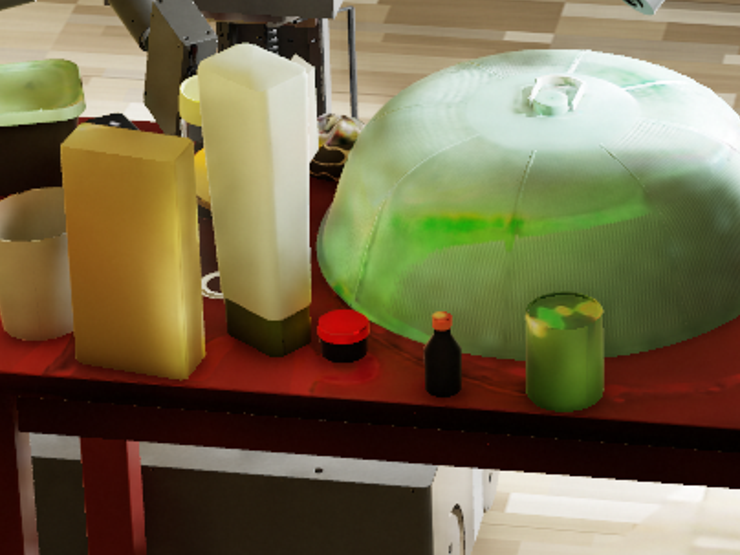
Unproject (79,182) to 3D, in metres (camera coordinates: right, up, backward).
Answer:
(-0.305, 0.100, -4.488)

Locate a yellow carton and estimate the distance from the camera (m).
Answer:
[136, 268], 4.516 m

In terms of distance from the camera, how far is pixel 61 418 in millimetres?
4679

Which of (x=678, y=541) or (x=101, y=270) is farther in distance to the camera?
(x=678, y=541)

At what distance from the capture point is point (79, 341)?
4590mm

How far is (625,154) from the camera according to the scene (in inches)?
182.92

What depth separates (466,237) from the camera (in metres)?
4.589

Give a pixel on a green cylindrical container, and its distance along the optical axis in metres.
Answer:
(570, 347), 4.450 metres

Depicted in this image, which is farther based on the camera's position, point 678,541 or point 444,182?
point 678,541

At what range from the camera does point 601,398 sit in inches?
177.64

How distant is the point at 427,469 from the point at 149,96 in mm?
653

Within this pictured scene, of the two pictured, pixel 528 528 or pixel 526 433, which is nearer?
pixel 526 433

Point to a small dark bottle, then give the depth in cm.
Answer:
[442, 363], 450.0 cm

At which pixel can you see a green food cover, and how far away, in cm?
[706, 237], 462.3 cm

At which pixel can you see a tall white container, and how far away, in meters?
(235,88), 4.455 meters

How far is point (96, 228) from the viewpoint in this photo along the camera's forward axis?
177.52 inches

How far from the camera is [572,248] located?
14.981 feet

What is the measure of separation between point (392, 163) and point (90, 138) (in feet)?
1.230

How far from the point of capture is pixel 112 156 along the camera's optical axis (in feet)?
14.624

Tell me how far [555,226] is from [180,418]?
46.3 cm

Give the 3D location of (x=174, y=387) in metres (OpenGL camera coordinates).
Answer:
(-0.209, -0.118, -4.565)

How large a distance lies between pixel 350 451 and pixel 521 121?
0.415m
